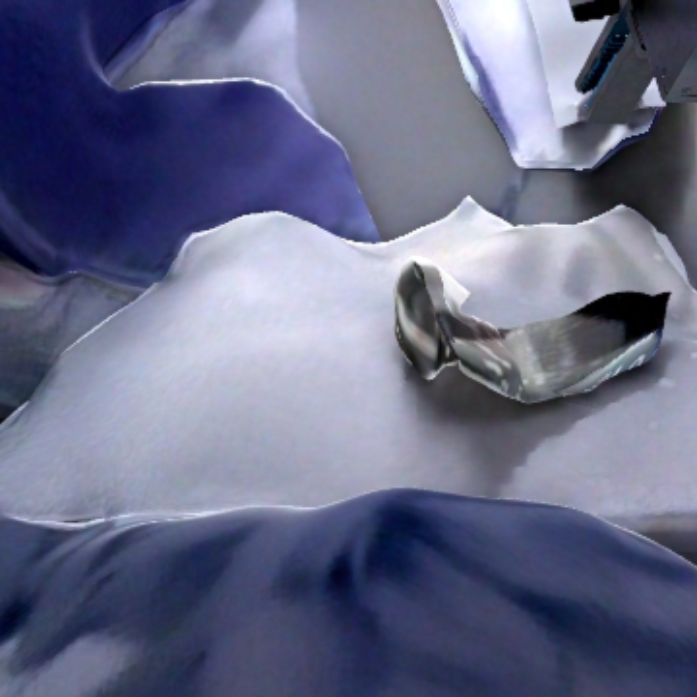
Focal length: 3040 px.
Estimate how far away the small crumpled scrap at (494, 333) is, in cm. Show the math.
True size ≈ 12.7 cm
Opposite edges: (395, 319), (653, 356)
Size in the image = √((653 − 395)² + (356 − 319)²) = 261 px
Distance from the camera = focal length × true size ÷ size in the image = 3040 × 12.7 ÷ 261 = 147.9 cm
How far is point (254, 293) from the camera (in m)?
1.54
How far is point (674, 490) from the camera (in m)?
1.43
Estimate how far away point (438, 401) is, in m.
1.48
